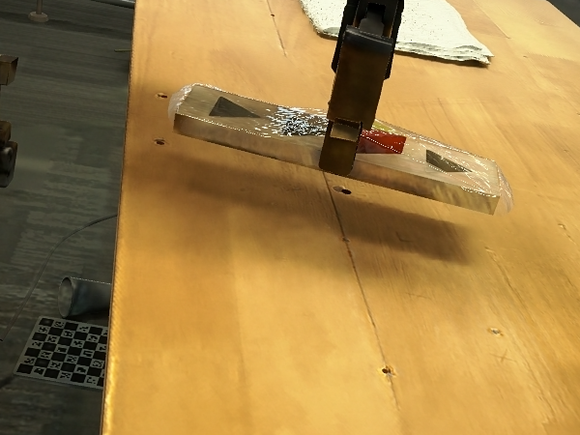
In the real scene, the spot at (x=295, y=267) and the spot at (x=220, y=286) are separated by 2.2 in, point to point.
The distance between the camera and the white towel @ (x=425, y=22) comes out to 40.6 in.
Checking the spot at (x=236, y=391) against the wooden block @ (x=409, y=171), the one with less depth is the spot at (x=236, y=391).
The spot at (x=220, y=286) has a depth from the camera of 19.7 in.
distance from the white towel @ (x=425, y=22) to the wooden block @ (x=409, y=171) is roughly 20.5 in
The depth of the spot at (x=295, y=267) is 21.0 in.
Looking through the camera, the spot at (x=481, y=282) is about 22.2 in away.
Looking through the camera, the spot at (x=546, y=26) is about 45.9 in away.
